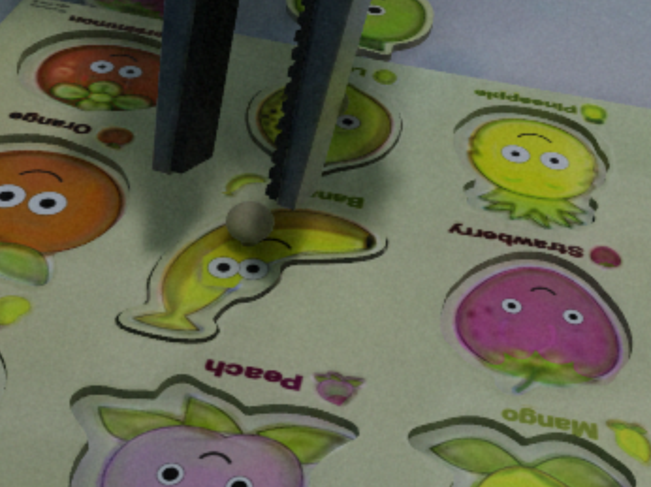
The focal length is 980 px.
Question: Depth to the spot at pixel (x=285, y=59), please.
Answer: It's 34.4cm away.

Question: Let me check the distance from the spot at pixel (x=625, y=121) to the spot at pixel (x=371, y=412).
Answer: Around 16.1cm, point to point.

Question: From the camera, how far is the spot at pixel (x=571, y=81)?
Answer: Depth: 36.1cm.

Question: What's the distance from my viewpoint to the spot at pixel (x=627, y=121)?
Answer: That's 33.3cm.

Question: Which one is farther, camera-wise: the spot at pixel (x=625, y=121) or the spot at pixel (x=271, y=482)?
Answer: The spot at pixel (x=625, y=121) is the farther one.

Question: What's the camera's distance to the spot at pixel (x=207, y=424)?
Answer: About 23.0cm.

Question: What's the depth of the spot at pixel (x=371, y=412) in this frame?
Answer: Depth: 23.1cm.

Question: Based on this photo, what's the distance between the spot at pixel (x=271, y=482) and the spot at pixel (x=627, y=121)?
Answer: roughly 18.8cm

